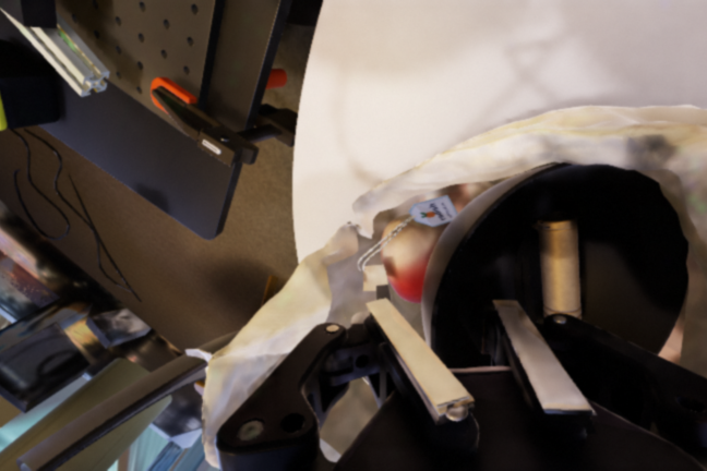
### Give me the fingertip distance to the small torch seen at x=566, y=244. A rough figure will do. Reply in plain English.
My estimate: 11 centimetres.

### How far is pixel x=167, y=129 displaced sideways from the gripper fingers? A rough figure will do. Reply in plain English.
Roughly 25 centimetres left.

### Which way and how far, horizontally and vertically, to line the fingers up with pixel x=251, y=48? A rough figure will do. Reply in plain English.
That's 13 centimetres left and 18 centimetres up.

### Must the jaws be moved left so they line up with pixel x=168, y=120?
Yep.

### How far is pixel x=167, y=129 beyond where the jaws currently end, along the gripper axis? A rough figure will do. Reply in plain English.
21 centimetres from the fingertips.

